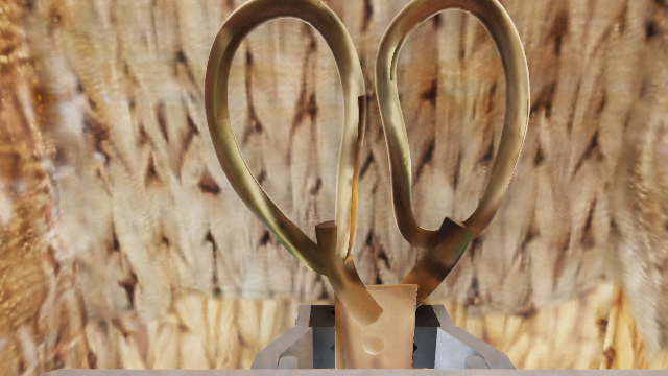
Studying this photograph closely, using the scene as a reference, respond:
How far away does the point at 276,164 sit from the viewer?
0.500ft

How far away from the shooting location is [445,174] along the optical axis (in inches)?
6.11

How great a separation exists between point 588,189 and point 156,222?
0.600ft

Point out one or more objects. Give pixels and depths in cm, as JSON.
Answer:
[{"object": "scissors", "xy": [366, 320], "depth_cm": 13.2}]

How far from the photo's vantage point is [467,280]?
168 millimetres

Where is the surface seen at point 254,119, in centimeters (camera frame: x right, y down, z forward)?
(-3.2, -2.7, 14.8)

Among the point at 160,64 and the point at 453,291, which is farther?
the point at 453,291

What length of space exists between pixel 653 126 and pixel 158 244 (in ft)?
0.670

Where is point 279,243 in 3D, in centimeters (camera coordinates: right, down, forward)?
(-2.4, 2.4, 16.2)

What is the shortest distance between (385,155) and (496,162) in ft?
0.140

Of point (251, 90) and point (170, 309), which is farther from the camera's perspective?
point (170, 309)

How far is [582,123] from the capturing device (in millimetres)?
151

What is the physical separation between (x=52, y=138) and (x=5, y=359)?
0.079 m

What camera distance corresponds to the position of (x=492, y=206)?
0.420 ft

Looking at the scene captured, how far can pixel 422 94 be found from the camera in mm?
146

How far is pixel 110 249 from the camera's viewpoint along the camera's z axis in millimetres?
161

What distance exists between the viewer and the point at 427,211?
0.159 metres
